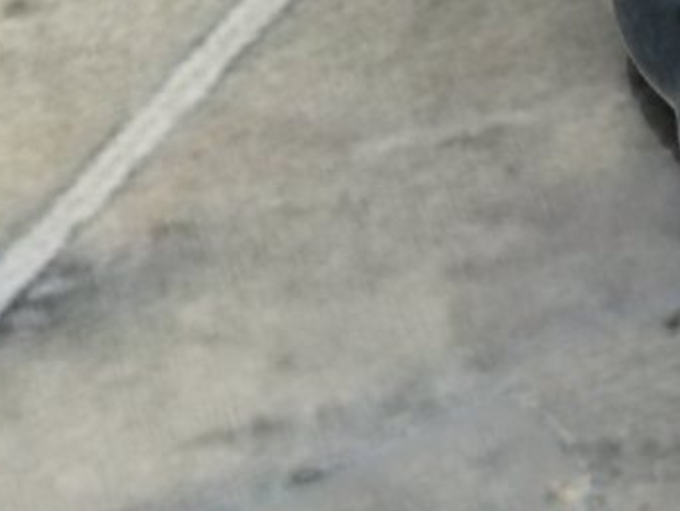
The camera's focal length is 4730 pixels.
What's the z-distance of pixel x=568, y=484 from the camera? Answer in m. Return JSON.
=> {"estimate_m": 0.421}
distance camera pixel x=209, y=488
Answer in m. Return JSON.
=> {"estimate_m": 0.426}
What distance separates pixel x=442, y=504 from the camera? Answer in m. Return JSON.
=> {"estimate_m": 0.422}
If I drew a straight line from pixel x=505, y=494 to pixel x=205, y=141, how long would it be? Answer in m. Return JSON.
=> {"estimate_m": 0.051}
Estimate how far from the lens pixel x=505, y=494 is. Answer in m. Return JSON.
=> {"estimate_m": 0.421}
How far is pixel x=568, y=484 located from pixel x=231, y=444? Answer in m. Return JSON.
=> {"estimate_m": 0.031}
